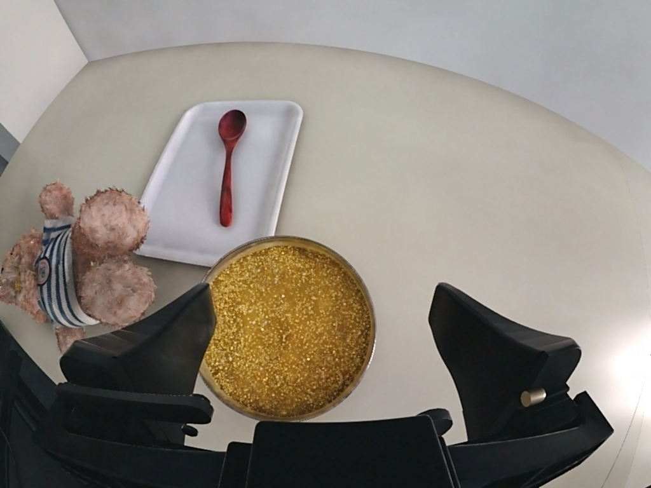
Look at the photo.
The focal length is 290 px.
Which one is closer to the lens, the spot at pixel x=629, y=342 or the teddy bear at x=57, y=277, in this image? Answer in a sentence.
The closer one is the teddy bear at x=57, y=277.
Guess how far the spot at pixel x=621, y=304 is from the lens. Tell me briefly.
Maybe 265 mm.
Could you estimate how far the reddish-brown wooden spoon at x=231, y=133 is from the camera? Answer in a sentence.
It's roughly 366 mm from the lens.
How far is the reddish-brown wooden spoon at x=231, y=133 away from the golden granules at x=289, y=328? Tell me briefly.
roughly 285 mm
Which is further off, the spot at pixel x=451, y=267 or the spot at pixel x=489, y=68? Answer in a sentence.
My answer is the spot at pixel x=489, y=68.
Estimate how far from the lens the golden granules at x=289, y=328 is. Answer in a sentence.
Its depth is about 219 mm.
